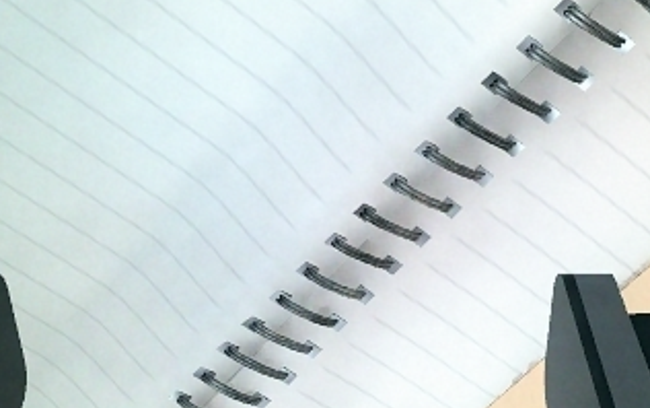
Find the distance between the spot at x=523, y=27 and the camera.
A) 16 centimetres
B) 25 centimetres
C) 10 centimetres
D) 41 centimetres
A

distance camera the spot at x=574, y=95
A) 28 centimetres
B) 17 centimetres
B

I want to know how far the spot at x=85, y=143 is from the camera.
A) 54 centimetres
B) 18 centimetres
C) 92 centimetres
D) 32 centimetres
B

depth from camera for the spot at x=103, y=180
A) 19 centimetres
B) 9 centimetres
A

